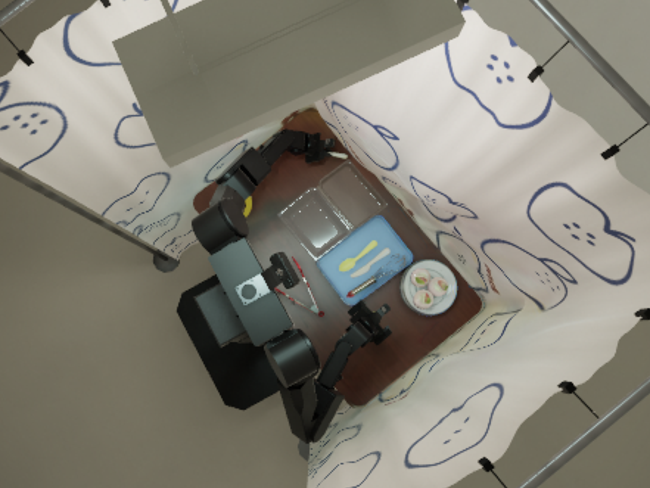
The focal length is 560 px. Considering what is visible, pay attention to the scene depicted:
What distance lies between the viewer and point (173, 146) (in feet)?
2.551

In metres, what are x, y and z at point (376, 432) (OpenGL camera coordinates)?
(0.146, -0.534, -1.569)

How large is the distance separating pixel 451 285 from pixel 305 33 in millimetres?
1393

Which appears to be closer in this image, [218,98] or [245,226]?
[218,98]

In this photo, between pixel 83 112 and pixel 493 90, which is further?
pixel 83 112

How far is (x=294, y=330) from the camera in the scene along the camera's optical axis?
1.428 m

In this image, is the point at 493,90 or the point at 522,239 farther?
the point at 522,239

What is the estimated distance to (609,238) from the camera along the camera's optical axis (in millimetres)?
1160

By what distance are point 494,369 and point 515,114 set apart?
0.592 meters

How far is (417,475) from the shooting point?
3.285ft

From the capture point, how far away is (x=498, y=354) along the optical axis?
146.0cm

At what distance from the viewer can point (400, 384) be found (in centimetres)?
191.8

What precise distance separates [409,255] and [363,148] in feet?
1.680

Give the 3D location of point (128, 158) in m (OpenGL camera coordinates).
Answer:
(-0.546, 0.238, -1.539)

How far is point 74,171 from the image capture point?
140.0 cm

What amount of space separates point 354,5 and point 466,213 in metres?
0.831

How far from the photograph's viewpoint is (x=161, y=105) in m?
0.788
